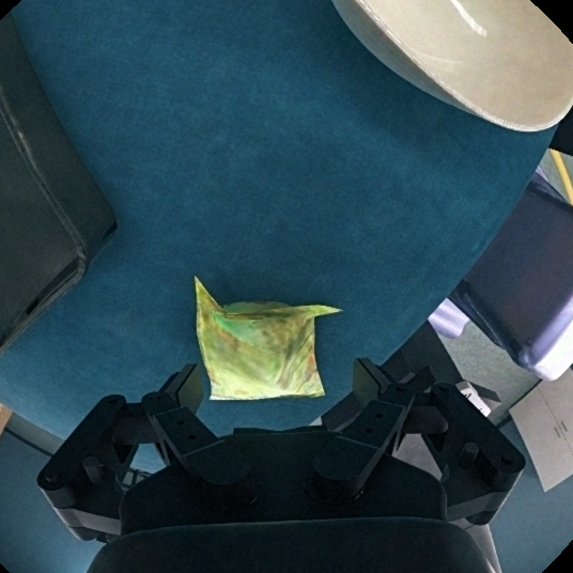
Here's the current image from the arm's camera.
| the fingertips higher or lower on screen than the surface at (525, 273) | Lower. |
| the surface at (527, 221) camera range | 22.6 cm. |
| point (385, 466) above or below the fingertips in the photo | Below. |
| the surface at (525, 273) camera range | 22.1 cm. |
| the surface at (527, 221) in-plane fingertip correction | Right: 32.5 cm, up: 12.6 cm. |
